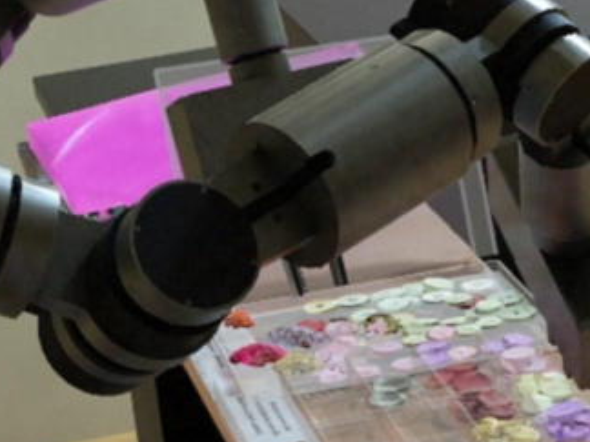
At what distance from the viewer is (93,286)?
147.9 centimetres

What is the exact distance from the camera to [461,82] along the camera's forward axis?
5.013 feet

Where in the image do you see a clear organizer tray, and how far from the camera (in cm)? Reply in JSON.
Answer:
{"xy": [386, 395], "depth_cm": 193.5}

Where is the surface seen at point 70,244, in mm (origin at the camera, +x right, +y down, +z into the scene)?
(-119, 13, 1494)

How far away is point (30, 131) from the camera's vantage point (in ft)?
8.668

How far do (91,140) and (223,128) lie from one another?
1.601 feet

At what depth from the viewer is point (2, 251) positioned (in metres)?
1.461

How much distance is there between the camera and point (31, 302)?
1490mm

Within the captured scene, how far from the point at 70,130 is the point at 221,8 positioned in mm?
528

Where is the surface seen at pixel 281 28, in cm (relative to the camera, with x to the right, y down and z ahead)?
(-1.0, -14.4, 210.3)

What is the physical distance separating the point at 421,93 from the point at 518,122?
0.091 metres

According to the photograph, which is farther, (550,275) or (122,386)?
(550,275)

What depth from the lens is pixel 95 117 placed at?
2.602 meters

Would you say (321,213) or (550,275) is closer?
(321,213)

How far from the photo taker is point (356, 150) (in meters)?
1.479

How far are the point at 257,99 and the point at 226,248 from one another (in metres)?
0.629

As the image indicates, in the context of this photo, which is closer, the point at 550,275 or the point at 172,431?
the point at 550,275

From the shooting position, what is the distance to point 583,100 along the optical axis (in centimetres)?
158.8
